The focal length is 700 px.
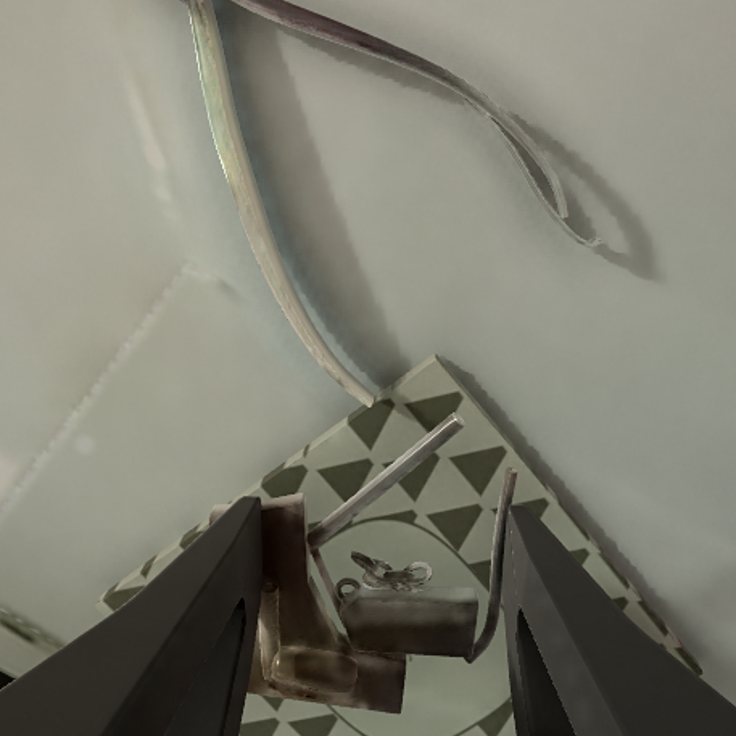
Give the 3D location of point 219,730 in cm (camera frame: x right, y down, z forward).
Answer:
(-1.9, 4.6, 9.4)

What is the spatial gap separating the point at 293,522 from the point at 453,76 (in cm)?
7.7

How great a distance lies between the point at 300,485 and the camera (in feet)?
0.477

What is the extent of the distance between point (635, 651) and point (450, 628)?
4.9cm

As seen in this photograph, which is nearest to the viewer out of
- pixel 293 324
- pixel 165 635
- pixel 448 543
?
pixel 165 635

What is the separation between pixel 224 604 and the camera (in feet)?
0.295

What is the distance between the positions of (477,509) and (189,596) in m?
0.079

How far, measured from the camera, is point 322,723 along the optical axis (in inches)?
6.53

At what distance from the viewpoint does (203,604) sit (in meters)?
0.081

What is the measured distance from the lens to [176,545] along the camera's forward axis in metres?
0.153

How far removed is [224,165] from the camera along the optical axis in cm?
11.9

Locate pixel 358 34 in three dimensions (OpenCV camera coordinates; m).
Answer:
(-0.002, -0.055, 0.112)

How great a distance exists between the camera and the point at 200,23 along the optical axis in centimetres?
11.3

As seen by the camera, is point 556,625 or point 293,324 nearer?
point 556,625

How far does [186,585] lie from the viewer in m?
0.081

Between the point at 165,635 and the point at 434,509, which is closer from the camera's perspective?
the point at 165,635

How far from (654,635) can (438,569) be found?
1.92 inches

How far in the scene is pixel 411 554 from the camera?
0.492 ft

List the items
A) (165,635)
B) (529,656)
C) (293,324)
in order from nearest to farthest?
(165,635)
(529,656)
(293,324)

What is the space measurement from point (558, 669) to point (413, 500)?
0.068 metres

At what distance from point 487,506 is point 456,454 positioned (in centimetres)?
1.3

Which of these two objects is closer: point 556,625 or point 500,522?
point 556,625

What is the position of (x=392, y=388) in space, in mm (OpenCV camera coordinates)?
(5, 4, 138)
